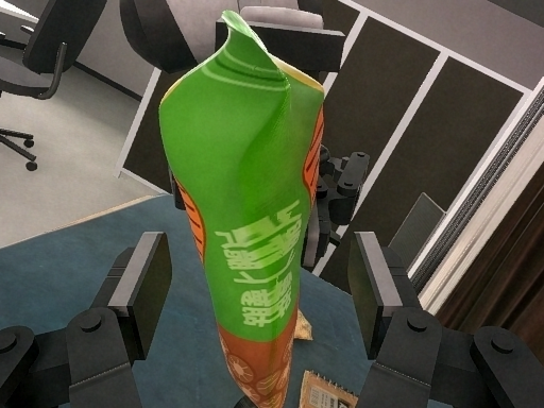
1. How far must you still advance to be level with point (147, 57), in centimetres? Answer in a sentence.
The axial distance from the jaws to point (147, 57) is 27.8 centimetres.
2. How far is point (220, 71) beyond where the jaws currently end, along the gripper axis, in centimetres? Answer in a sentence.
Projected onto the approach axis, the distance from the fingertips to point (220, 71) comes to 0.8 centimetres.
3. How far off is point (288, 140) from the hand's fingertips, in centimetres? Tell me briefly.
Measured from the fingertips, point (288, 140) is 4.1 centimetres away.
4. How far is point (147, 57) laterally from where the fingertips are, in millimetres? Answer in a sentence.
Centering the tool tip on point (147, 57) calls for a sideways translation of 112 millimetres to the left.
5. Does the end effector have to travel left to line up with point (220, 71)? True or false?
true
